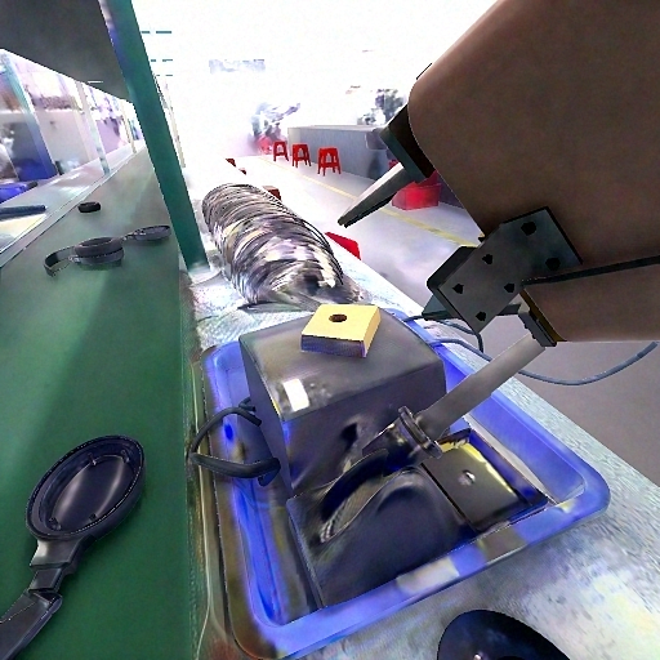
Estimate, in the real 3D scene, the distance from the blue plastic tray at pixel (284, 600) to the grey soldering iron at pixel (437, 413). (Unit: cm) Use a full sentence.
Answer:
The distance from the blue plastic tray at pixel (284, 600) to the grey soldering iron at pixel (437, 413) is 16.6 centimetres.
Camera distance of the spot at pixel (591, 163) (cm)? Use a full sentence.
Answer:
Measured from the camera, the spot at pixel (591, 163) is 11.3 centimetres away.
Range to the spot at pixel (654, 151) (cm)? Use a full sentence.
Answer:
The depth of the spot at pixel (654, 151) is 10.2 centimetres.
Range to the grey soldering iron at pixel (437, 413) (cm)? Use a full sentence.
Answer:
Along the camera's viewing axis, the grey soldering iron at pixel (437, 413) is 27.0 centimetres out.
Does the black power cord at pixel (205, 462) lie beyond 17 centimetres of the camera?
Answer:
Yes
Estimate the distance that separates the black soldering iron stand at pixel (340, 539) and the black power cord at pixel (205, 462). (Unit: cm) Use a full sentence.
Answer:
Going straight from the black soldering iron stand at pixel (340, 539) to the black power cord at pixel (205, 462) covers 13.7 centimetres.
